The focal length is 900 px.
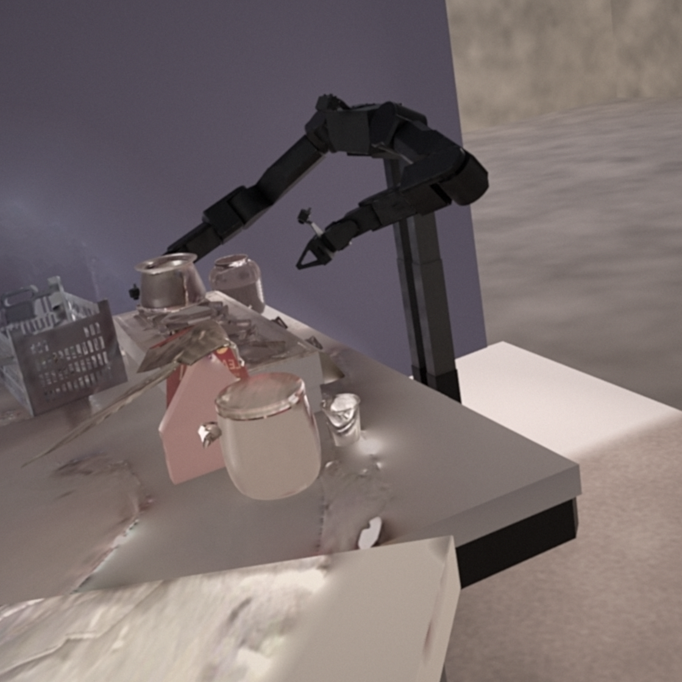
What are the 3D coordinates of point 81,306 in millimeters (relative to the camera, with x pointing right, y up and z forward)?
(-729, 96, 2537)

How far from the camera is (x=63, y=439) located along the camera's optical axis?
151.7 centimetres

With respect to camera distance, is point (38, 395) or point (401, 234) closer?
point (38, 395)

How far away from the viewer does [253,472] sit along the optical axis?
1.602m

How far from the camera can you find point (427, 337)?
2674mm

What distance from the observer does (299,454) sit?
1608 mm

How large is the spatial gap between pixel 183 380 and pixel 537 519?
4.421 ft

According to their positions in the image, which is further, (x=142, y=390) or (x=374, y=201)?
(x=374, y=201)

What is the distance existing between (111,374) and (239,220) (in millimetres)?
609

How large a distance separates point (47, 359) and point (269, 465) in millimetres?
965

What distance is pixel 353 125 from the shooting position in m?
2.438

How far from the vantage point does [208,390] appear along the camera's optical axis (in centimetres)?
177.2

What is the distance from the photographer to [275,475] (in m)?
1.600

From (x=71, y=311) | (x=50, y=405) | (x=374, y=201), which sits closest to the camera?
(x=374, y=201)

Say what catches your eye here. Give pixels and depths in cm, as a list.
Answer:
- white tub (257, 446): 158.2 cm
- grey plastic crate (28, 372): 223.5 cm
- packet (192, 396): 176.3 cm
- steel pot (163, 286): 230.7 cm
- small shiny cup (347, 432): 179.3 cm

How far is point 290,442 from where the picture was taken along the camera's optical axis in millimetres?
1594

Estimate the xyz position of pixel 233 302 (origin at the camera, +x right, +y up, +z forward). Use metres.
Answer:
(-0.291, 0.104, 2.452)

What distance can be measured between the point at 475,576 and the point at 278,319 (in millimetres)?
976
